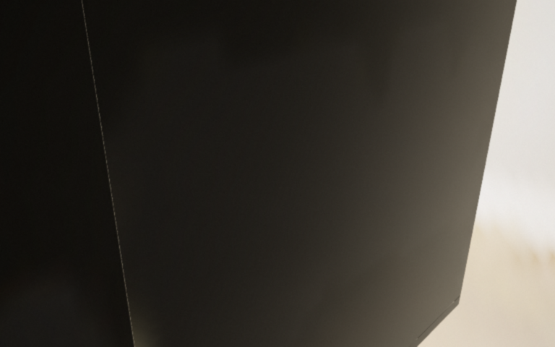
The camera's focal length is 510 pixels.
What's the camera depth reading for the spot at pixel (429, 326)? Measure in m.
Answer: 2.06
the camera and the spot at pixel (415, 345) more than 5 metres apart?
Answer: No.
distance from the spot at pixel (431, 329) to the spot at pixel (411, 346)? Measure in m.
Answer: 0.16
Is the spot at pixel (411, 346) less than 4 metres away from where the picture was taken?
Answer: Yes.
